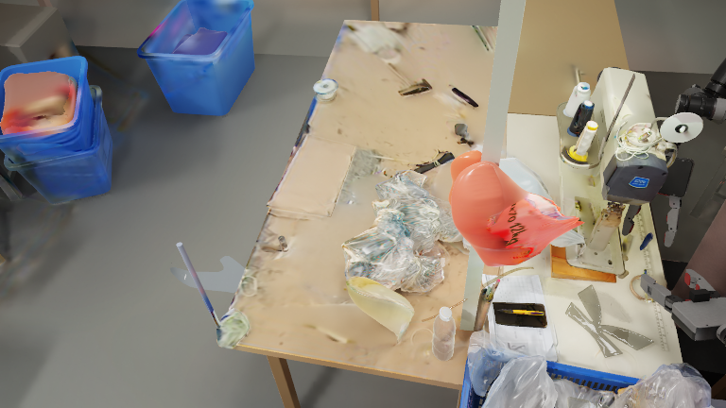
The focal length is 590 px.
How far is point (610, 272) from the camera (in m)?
1.819
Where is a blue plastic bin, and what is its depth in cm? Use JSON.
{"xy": [578, 373], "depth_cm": 154.6}
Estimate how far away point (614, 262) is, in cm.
184.7
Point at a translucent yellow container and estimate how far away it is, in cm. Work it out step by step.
Position in the image: (379, 301)
Edge pixels: (353, 276), (408, 327)
Apparent span = √((408 - 353)² + (327 - 276)²) = 75 px
Real span ≈ 20.4 cm
Distance from the camera = focal length · real span / apparent span = 590 · 20.4 / 75 = 160.5 cm
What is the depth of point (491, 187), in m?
1.161
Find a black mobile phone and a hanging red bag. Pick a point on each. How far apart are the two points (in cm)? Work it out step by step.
Black mobile phone: pixel (526, 320), depth ≈ 171.0 cm
Hanging red bag: pixel (512, 229), depth ≈ 123.7 cm
Difference in the image plane ≈ 32.6 cm
Depth difference = 171.0 - 123.7 = 47.3 cm
Total distance = √(difference in the image plane² + depth difference²) = √(32.6² + 47.3²) = 57.4 cm
